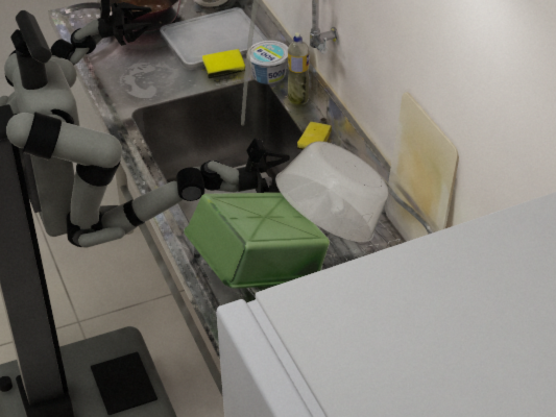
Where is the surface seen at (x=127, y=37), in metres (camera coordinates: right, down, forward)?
(-0.407, -0.465, 3.160)

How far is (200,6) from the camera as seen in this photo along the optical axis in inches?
145.37

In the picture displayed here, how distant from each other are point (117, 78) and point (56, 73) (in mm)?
686

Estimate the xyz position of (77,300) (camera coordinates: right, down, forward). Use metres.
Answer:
(-0.683, 0.315, 3.981)

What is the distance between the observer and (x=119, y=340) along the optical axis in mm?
3578

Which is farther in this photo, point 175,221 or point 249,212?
point 175,221

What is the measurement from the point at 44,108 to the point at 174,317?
142.3 cm

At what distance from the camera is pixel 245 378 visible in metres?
1.409

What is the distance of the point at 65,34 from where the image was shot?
3566 millimetres

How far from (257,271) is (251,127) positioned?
1037 mm

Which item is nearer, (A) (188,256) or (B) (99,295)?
(A) (188,256)

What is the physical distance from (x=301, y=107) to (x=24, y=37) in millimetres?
937

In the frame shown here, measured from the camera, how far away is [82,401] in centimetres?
340.0

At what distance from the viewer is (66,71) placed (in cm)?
288.9

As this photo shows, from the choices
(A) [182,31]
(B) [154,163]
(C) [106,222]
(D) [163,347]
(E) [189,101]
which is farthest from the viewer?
(D) [163,347]

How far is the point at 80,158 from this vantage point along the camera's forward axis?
2.608 m

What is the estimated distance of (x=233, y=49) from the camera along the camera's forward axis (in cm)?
349.3

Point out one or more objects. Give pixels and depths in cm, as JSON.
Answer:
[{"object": "translucent plastic bowl", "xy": [325, 178], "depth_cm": 263.8}, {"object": "grey metallic tap", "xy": [315, 42], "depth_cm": 299.2}, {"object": "green plastic tub", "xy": [220, 231], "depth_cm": 253.6}, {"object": "yellow sponge", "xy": [216, 69], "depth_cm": 339.2}]
